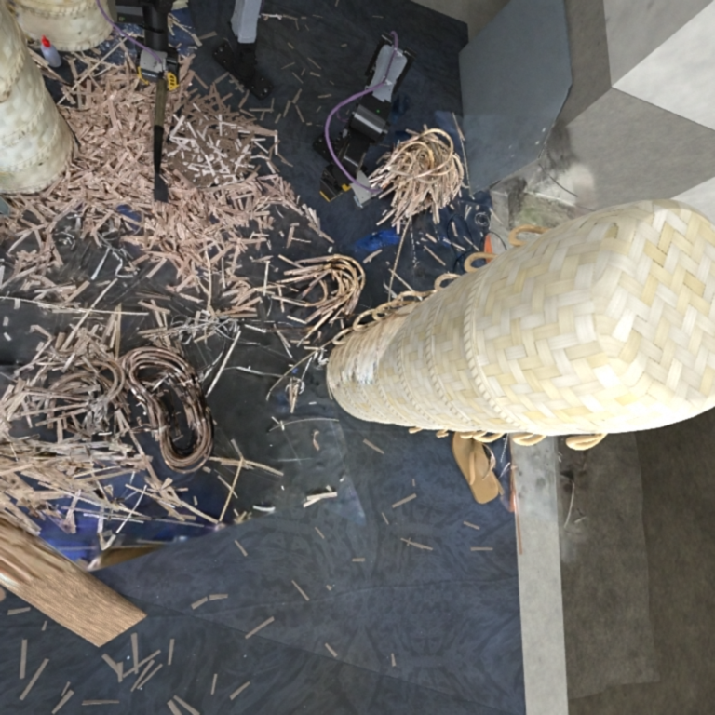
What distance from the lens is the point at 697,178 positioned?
151.0cm

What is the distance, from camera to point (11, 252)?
40.98 inches

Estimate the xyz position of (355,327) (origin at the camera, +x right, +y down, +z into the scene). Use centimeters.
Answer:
(-0.6, -8.1, 111.5)

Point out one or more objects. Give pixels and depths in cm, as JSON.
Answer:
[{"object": "woven bamboo baskets", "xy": [366, 369], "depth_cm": 95.2}, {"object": "flat grey panel", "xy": [529, 85], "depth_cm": 139.7}]

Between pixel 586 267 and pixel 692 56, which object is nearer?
pixel 586 267

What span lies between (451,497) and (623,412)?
98.3 centimetres

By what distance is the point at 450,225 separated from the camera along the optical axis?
5.017ft

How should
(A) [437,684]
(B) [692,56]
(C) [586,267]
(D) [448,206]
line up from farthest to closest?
(D) [448,206], (A) [437,684], (B) [692,56], (C) [586,267]

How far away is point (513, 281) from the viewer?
51.4 centimetres

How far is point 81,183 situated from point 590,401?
50.37 inches

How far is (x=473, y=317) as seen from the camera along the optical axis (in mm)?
571

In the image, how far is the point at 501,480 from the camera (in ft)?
4.68

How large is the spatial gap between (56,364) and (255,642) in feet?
2.85

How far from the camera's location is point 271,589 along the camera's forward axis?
44.15 inches

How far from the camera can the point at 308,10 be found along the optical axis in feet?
4.81

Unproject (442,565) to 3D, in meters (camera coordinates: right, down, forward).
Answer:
(0.268, 0.654, 1.303)

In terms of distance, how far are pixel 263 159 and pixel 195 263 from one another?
16.25 inches

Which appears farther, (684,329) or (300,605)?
(300,605)
